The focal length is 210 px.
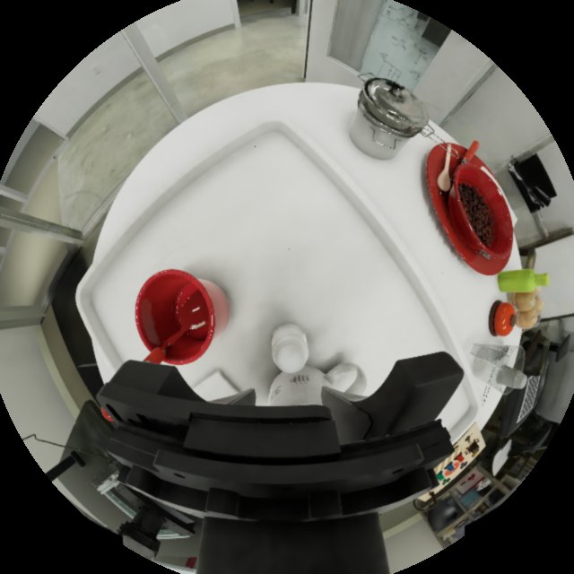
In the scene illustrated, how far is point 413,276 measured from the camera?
0.785 ft

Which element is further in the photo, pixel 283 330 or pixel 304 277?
pixel 304 277

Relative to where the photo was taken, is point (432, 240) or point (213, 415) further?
point (432, 240)

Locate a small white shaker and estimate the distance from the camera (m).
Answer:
[292, 343], 0.190 m

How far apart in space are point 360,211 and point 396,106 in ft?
0.501

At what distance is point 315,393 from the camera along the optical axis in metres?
0.177

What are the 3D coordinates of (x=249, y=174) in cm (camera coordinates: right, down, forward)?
(-5.1, -15.5, 25.9)

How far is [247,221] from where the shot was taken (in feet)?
0.843

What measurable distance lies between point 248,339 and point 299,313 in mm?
70

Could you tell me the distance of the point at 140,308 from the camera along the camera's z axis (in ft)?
0.582

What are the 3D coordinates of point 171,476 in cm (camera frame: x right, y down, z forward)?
(-2.3, 3.8, 2.5)

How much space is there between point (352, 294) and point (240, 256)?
5.83 inches

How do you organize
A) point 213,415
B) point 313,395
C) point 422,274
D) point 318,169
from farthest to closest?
point 318,169 → point 422,274 → point 313,395 → point 213,415

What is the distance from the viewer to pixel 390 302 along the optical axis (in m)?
0.256

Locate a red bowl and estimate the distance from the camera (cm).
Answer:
[504,233], 21.8 cm

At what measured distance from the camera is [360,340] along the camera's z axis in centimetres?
25.4

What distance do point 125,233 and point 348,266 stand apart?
0.316 meters

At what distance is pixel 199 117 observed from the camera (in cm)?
26.7

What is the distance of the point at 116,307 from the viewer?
0.841 feet
